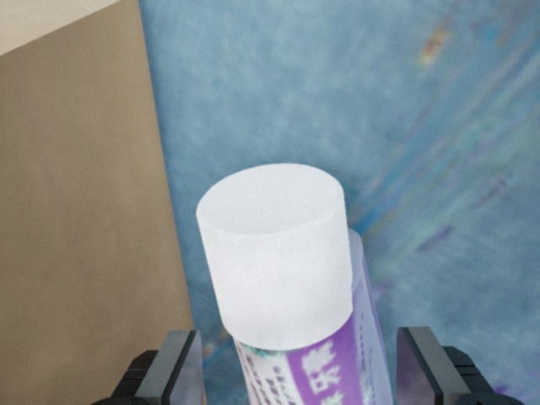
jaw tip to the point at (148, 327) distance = 5 centimeters
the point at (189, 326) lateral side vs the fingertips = left
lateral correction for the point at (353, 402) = right
